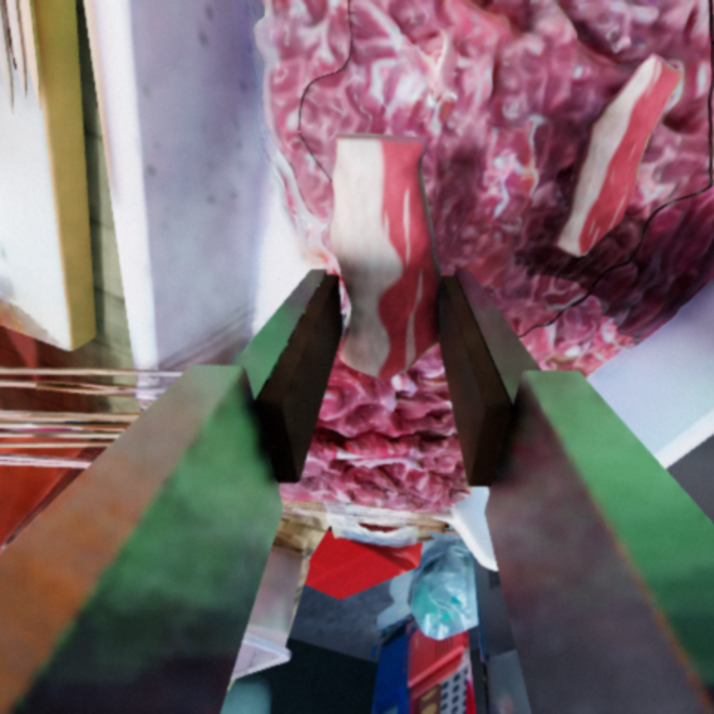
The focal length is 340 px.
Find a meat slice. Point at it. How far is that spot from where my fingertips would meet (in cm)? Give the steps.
Where the fingertips would meet: pixel (389, 302), depth ≈ 8.2 cm
Meat slice: pixel (375, 235), depth ≈ 6.5 cm
Forward = object depth - fingertip depth = 6.5 - 8.2 = -1.7 cm
Right of the fingertips ≈ -0.3 cm
Down from the fingertips ≈ -1.1 cm
Straight-line distance = sqrt(forward^2 + right^2 + down^2) = sqrt((-1.7)^2 + (-0.3)^2 + (-1.1)^2) = 2.0 cm
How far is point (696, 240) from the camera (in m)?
0.140
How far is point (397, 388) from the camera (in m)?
0.176
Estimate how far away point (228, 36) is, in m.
0.113
